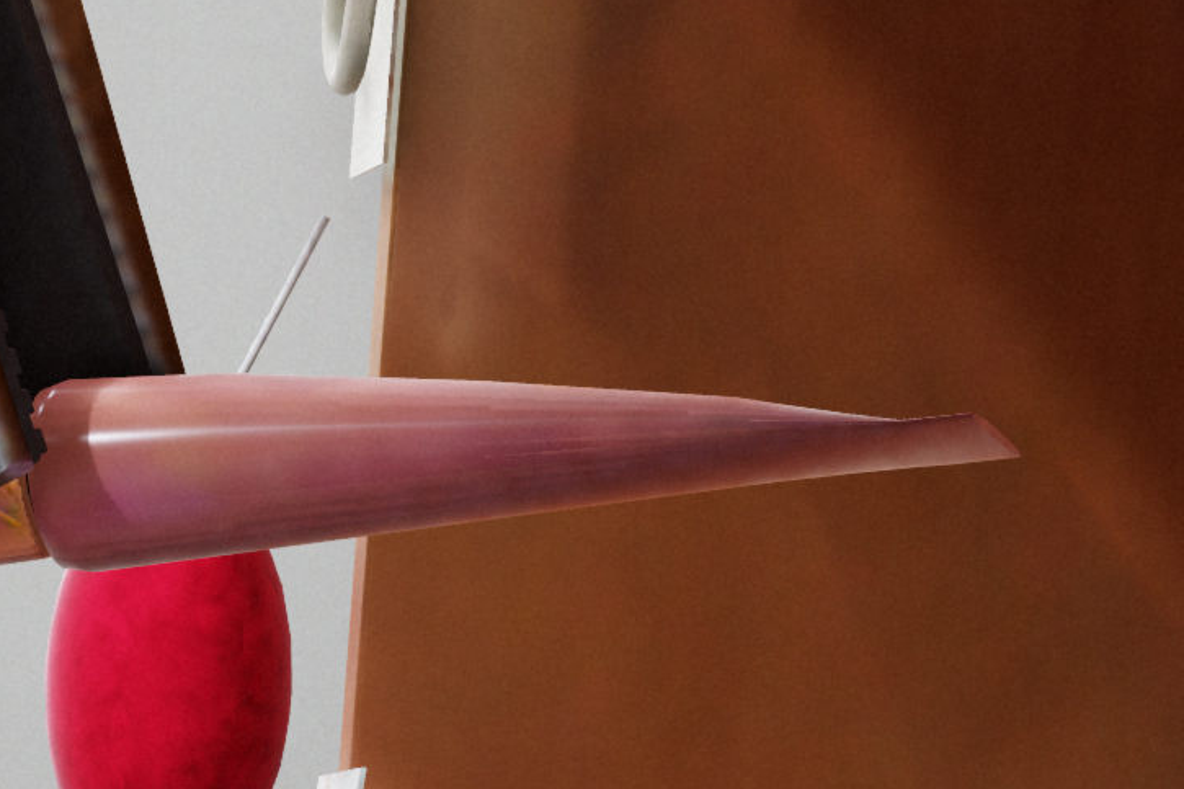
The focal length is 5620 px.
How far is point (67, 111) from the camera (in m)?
0.577
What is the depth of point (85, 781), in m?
1.162
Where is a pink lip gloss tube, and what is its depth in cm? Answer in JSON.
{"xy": [146, 458], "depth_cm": 55.3}
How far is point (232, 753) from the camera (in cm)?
114.9
